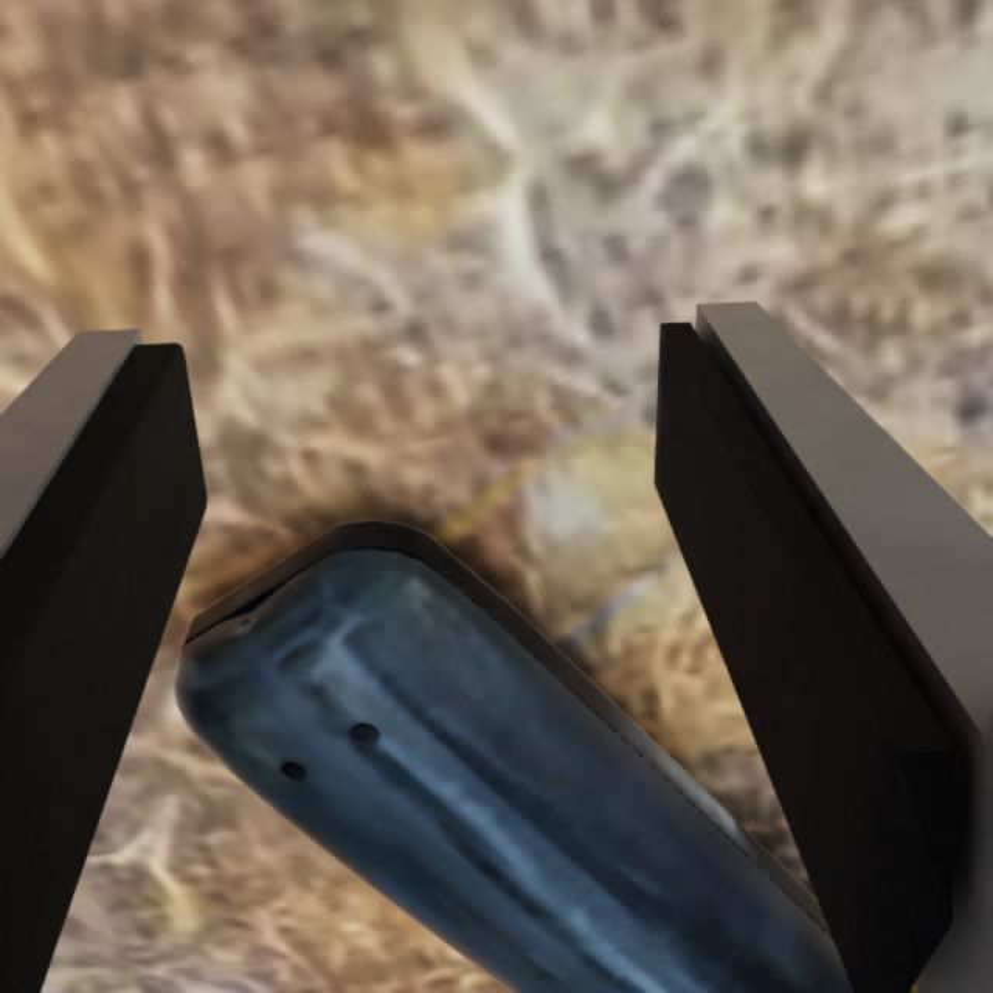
How far past the fingertips, in the pointing direction, is the dark remote control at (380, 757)?
4.1 centimetres.

From this vantage point, how far off is the surface at (892, 236)?
12.8 centimetres.

To point the jaws dead-on at the dark remote control, how much should they move horizontally and vertically in the tool frame?
Left: 0.7 centimetres, down: 6.5 centimetres.

Tell me the horizontal and vertical moves to align the end effector with the surface at (146, 896).
Left: 5.3 centimetres, down: 12.8 centimetres.

In this wrist-cam shot, should you move up or down to point straight at the surface at (652, 56)?
Up.

In the left-right direction, how far is the surface at (652, 56) from the fingers?
Right: 2.3 centimetres.

how far forward must the claw go to be level with the surface at (652, 56)
4.8 centimetres.

